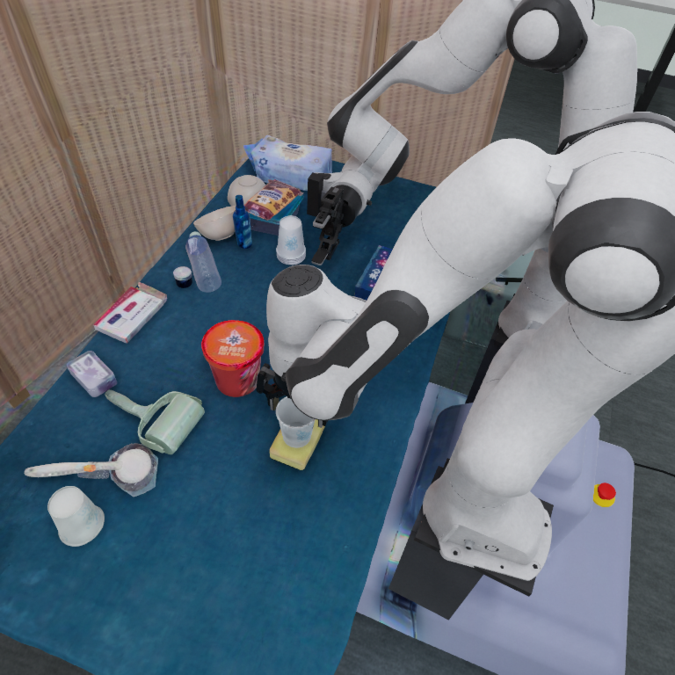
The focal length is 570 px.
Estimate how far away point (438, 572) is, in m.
1.06
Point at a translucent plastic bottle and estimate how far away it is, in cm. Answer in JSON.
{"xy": [207, 268], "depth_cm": 130.1}
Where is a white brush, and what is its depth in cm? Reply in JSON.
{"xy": [131, 474], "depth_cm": 98.3}
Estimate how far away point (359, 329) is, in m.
0.62
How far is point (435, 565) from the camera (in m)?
1.04
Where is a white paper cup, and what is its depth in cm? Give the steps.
Position in the image: (84, 523)
Edges: (58, 531), (89, 500)
Apparent size = √((89 - 58)² + (531 - 500)²) = 44 px
Real size ≈ 7.0 cm
Depth = focal length × real size / apparent size = 570 × 7.0 / 44 = 90.7 cm
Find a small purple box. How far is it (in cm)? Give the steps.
Position in the image: (88, 368)
Edges: (80, 383), (103, 363)
Apparent size = √((103 - 80)² + (383 - 363)²) = 30 px
Real size ≈ 5.9 cm
Depth = focal length × real size / apparent size = 570 × 5.9 / 30 = 112.1 cm
